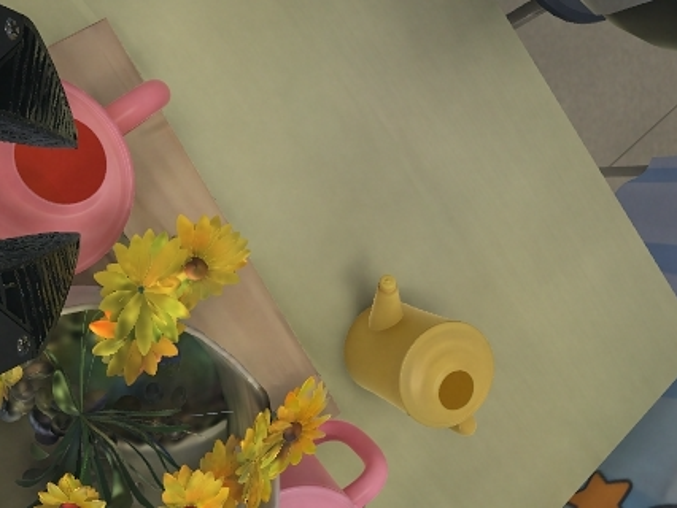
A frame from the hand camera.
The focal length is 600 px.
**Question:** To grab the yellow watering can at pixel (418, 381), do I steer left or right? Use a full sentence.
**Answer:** Relative to the end effector, the yellow watering can at pixel (418, 381) falls on the right.

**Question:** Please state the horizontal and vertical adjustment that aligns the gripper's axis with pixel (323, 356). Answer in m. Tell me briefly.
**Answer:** It's 0.072 meters to the right and 0.169 meters down.

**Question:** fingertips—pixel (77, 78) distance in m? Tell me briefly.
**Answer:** Straight-line range from the fingertips to pixel (77, 78): 0.305 meters.

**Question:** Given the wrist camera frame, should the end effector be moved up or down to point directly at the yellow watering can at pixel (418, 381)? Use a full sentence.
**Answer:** In the camera picture, the vertical way to aim at the yellow watering can at pixel (418, 381) is down.

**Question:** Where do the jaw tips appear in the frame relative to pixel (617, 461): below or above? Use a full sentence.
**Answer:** The jaw tips appear above pixel (617, 461) in the frame.

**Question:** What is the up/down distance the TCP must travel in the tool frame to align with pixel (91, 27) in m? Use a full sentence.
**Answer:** In the gripper frame, the vertical correction needed to align with pixel (91, 27) is 0.125 meters up.

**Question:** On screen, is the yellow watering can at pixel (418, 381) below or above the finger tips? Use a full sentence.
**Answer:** The yellow watering can at pixel (418, 381) appears below the finger tips in the camera image.

